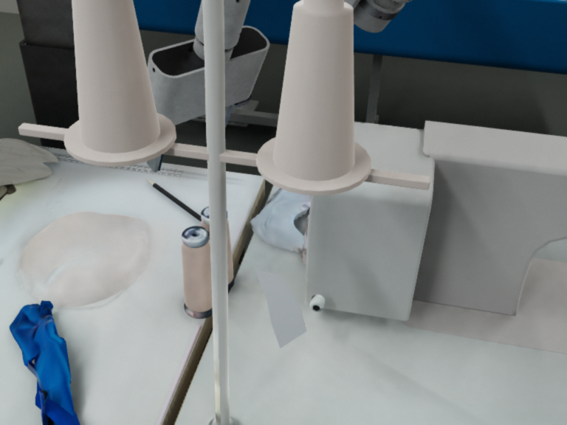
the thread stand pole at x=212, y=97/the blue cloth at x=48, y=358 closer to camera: thread stand pole
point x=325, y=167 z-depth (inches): 17.6
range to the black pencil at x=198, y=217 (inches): 37.9
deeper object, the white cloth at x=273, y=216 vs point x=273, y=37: point x=273, y=37
